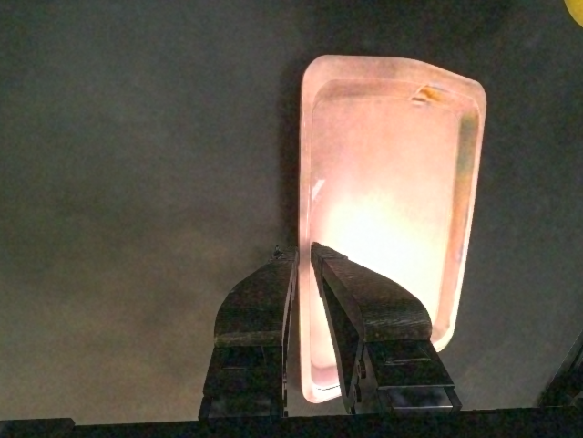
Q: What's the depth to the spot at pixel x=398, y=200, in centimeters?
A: I'd say 18.4 cm.
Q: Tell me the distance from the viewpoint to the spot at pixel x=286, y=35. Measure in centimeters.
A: 13.6 cm or so.
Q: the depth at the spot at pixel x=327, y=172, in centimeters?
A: The depth is 15.6 cm.
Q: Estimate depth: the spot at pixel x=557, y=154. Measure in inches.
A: It's roughly 10.1 in from the lens.
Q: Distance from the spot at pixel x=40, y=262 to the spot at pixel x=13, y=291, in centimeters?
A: The distance is about 1.6 cm.
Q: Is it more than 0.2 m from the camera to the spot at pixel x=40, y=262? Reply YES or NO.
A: NO
